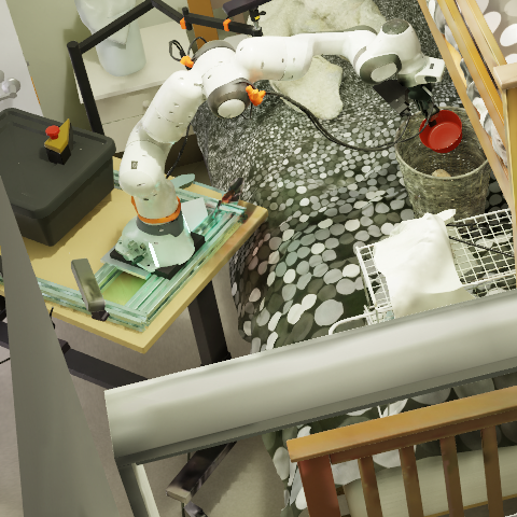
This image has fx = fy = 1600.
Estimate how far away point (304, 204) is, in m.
4.586
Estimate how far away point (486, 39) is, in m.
3.304
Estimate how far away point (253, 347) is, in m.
4.403
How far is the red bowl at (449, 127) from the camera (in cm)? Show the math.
True size ≈ 11.5 cm
Edge pixels: (430, 149), (458, 116)
Size in pixels = sqrt((458 - 430)^2 + (149 - 116)^2) = 43 px
Depth = focal length * true size / size in pixels = 1600 * 11.5 / 43 = 427.9 cm
